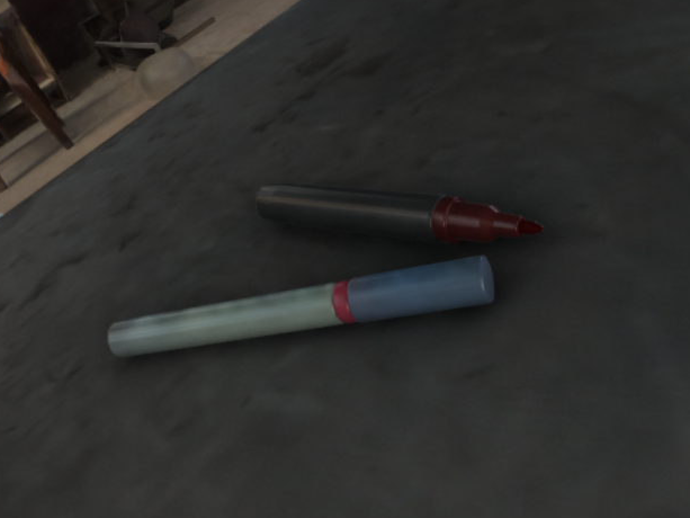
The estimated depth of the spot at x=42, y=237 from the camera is 0.386 metres.
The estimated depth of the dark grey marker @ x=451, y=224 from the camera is 0.233 metres.
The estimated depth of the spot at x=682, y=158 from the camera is 0.231 metres.
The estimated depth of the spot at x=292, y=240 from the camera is 0.285 metres.
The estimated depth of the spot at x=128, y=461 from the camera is 0.222 metres.
